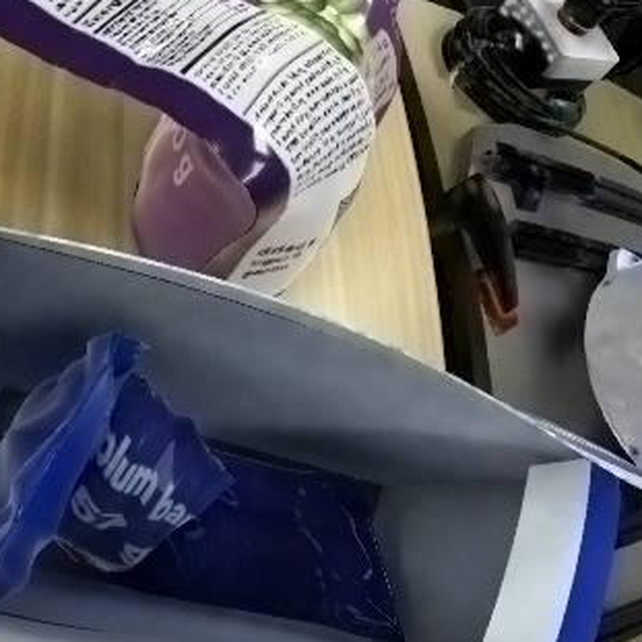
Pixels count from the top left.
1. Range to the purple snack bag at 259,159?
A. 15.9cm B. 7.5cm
A
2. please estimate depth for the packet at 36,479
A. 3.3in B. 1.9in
A
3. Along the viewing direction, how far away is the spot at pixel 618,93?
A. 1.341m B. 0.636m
B
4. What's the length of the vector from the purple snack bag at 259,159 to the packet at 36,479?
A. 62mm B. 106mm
B
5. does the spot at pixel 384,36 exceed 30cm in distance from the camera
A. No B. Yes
A
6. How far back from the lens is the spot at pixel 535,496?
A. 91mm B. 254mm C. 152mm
C
